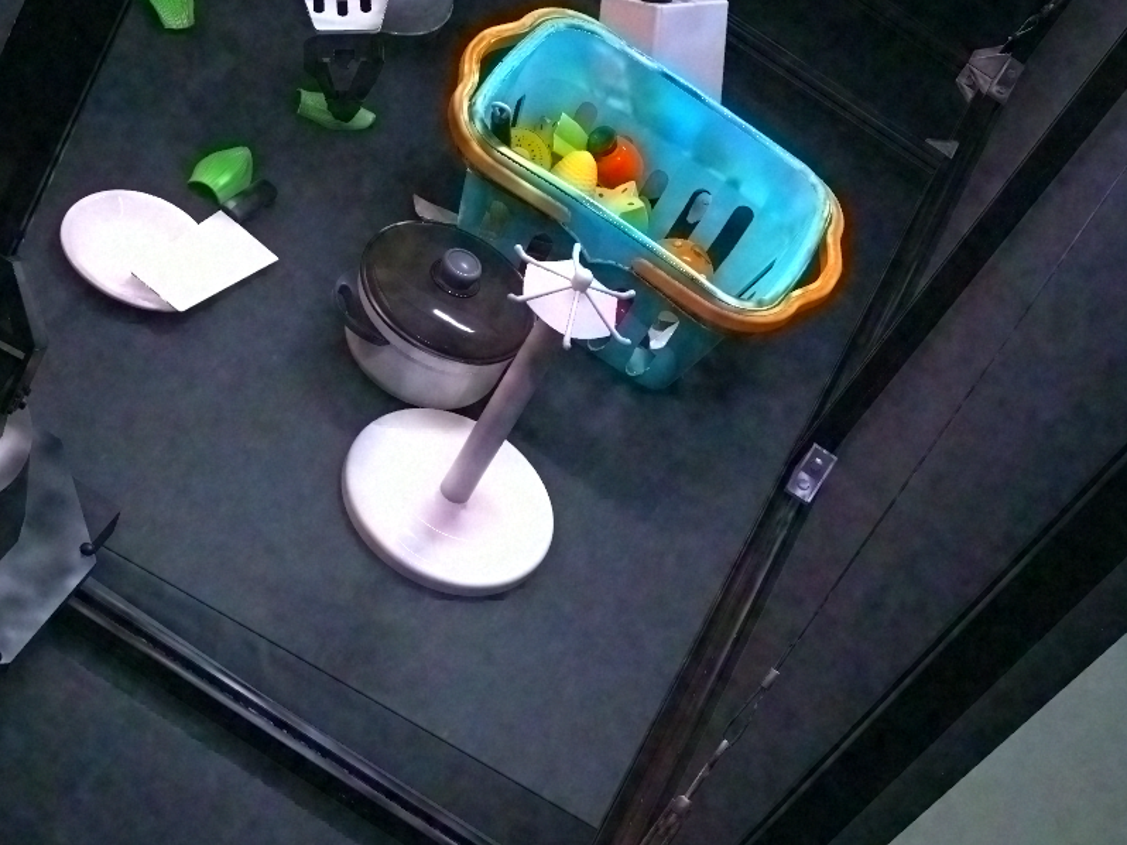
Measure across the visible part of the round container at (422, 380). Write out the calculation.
Actual size ~ 11.6 cm
Edges: (331, 304), (483, 396)
Size in pixels = sqrt((483 - 331)**2 + (396 - 304)**2) = 178 px
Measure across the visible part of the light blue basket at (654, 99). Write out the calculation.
Actual size ~ 26.2 cm
Edges: (456, 90), (788, 320)
Size in pixels = sqrt((788 - 456)**2 + (320 - 90)**2) = 404 px
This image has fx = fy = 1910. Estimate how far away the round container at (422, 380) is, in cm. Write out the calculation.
Distance from the camera = focal length * actual size / size in pixels = 1910 * 11.6 / 178 = 124.5 cm
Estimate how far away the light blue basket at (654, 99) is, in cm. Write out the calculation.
Distance from the camera = focal length * actual size / size in pixels = 1910 * 26.2 / 404 = 123.9 cm
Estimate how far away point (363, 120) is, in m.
1.374
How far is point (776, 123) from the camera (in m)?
1.588
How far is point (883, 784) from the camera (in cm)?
64.4
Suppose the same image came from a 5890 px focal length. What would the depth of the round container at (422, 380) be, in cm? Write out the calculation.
Distance from the camera = focal length * actual size / size in pixels = 5890 * 11.6 / 178 = 383.8 cm
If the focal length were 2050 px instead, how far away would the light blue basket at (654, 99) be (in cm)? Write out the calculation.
Distance from the camera = focal length * actual size / size in pixels = 2050 * 26.2 / 404 = 132.9 cm
